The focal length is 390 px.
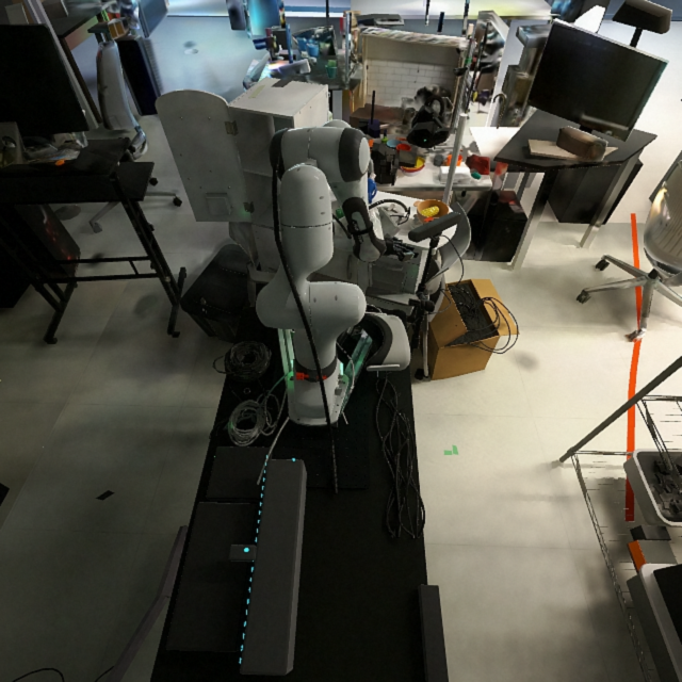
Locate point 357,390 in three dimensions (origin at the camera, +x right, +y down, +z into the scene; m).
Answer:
(0.051, 0.154, 1.221)

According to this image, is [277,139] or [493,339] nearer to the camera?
[277,139]

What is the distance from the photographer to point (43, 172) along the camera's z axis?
168.5 cm

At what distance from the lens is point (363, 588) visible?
92.2 cm

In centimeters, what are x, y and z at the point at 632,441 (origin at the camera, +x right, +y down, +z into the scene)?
(143.0, 49.4, 192.6)

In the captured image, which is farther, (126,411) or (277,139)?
(126,411)

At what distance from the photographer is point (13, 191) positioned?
6.115ft

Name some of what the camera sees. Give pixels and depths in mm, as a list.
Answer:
- fridge door (204, 119): 1386 mm

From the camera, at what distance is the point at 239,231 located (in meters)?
1.770

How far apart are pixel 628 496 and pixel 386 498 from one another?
1.410 m

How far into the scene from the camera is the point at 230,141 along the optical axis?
1442 millimetres

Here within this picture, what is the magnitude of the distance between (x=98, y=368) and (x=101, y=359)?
5.8 cm

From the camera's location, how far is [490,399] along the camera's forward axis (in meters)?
2.071

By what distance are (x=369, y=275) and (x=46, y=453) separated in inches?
69.33

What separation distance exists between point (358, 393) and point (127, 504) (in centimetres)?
127.3

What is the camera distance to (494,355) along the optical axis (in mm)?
2243

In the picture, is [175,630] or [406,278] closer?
[175,630]

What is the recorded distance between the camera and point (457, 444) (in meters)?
1.918
